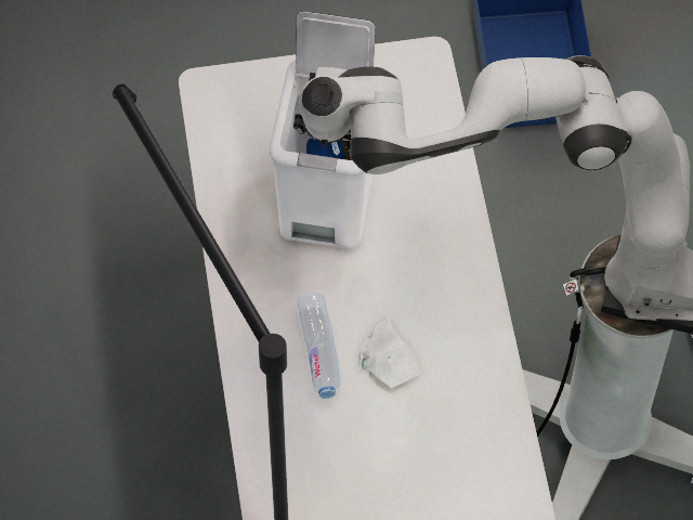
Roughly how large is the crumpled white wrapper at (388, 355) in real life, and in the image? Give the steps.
Physical size ≈ 9.7 cm
Edge pixels: (369, 370), (407, 343)
Size in the image = sqrt((407 - 369)^2 + (370 - 343)^2) = 47 px
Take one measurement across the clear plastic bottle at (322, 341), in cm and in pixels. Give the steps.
Physical size ≈ 5.8 cm
Edge pixels: (305, 345), (334, 340)
Size in the image = sqrt((334 - 305)^2 + (345 - 340)^2) = 29 px
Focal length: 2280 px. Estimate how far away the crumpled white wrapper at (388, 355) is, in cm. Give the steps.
Distance from the camera = focal length * physical size / size in the image = 2280 * 9.7 / 47 = 470.6 cm
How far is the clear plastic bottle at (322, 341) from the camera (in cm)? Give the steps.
Distance from the camera = focal length * physical size / size in the image = 2280 * 5.8 / 29 = 456.0 cm
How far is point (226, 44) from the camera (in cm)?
581.2
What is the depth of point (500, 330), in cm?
456.0
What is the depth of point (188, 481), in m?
5.21
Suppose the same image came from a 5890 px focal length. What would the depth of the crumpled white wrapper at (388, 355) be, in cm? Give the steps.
Distance from the camera = focal length * physical size / size in the image = 5890 * 9.7 / 47 = 1215.6 cm
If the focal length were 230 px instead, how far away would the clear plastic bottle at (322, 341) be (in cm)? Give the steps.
Distance from the camera = focal length * physical size / size in the image = 230 * 5.8 / 29 = 46.0 cm
